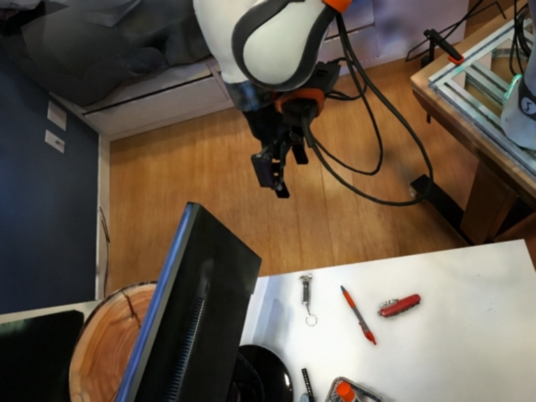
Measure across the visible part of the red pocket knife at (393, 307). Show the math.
Actual span ≈ 9.5 cm
Edges: (377, 313), (420, 298)
Span in pixels = √((420 − 377)² + (313 − 298)²) = 46 px
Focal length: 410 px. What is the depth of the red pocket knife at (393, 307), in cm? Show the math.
Depth = focal length × actual span / span in pixels = 410 × 9.5 / 46 = 84.7 cm
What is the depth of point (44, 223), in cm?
174.8
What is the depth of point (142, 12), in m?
1.665
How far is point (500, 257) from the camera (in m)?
0.854
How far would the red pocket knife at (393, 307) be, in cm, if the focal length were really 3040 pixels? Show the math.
Depth = focal length × actual span / span in pixels = 3040 × 9.5 / 46 = 627.8 cm
